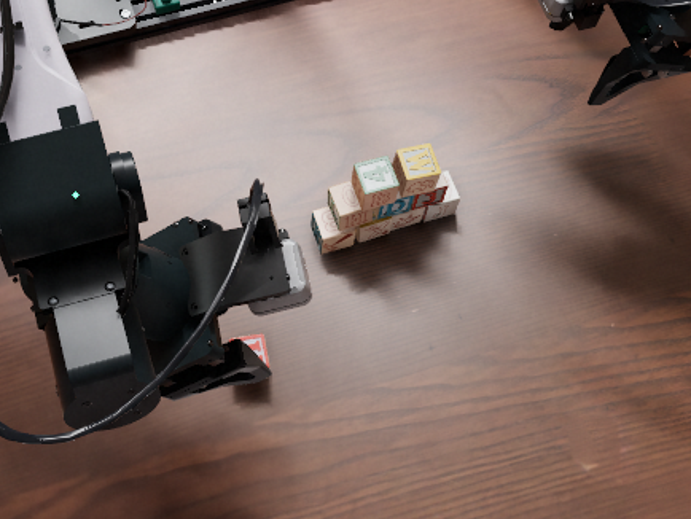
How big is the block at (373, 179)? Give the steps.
True size ≈ 3.8 cm
Edges: (368, 160), (380, 205)
Size in pixels = √((380 - 368)² + (205 - 160)²) = 47 px
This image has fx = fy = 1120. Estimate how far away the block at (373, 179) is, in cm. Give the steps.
Depth = focal length · true size / size in pixels = 1120 · 3.8 / 47 = 90.6 cm
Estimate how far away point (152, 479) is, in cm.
89.5
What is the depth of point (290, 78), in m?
1.051
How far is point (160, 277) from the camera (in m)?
0.710
